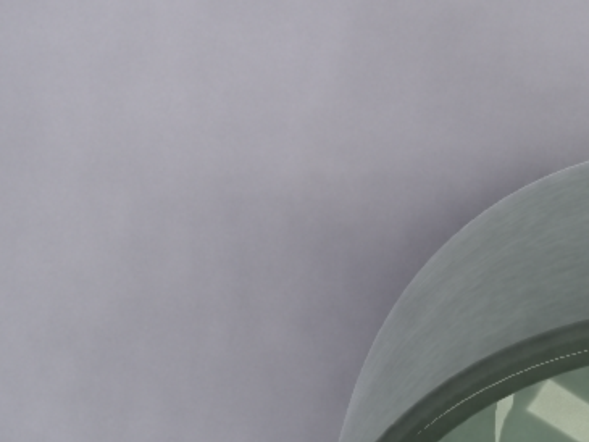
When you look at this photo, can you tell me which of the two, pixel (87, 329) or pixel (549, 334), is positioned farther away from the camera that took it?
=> Pixel (87, 329)
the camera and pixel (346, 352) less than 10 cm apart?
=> No
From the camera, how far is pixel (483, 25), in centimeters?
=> 21.0 cm
